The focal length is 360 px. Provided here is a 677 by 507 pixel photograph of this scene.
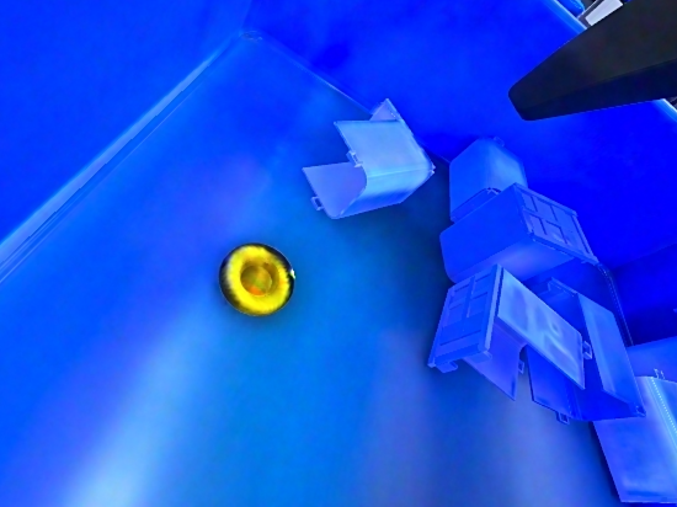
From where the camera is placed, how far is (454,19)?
14.4cm

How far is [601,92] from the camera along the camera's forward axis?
0.07 meters

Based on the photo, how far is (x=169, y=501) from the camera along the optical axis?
76 millimetres

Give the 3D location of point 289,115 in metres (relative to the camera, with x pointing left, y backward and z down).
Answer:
(0.022, -0.151, -0.061)

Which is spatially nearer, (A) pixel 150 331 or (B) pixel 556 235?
(A) pixel 150 331

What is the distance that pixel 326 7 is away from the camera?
0.494 ft

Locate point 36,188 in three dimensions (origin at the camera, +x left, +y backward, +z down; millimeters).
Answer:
(66, -75, -15)

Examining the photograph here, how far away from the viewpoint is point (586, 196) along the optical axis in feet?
0.65

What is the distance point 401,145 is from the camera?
133 millimetres

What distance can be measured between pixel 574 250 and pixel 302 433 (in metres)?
0.11

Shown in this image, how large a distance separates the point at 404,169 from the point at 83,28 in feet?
0.32

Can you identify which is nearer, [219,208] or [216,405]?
[216,405]

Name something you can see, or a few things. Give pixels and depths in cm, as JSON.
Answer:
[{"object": "plastic housing", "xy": [505, 212], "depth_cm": 13.6}]

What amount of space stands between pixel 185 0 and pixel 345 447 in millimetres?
127

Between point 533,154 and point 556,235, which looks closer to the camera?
point 556,235

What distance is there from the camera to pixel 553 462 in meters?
0.14

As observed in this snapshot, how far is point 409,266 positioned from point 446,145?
8.3 cm

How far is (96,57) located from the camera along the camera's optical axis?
68 mm
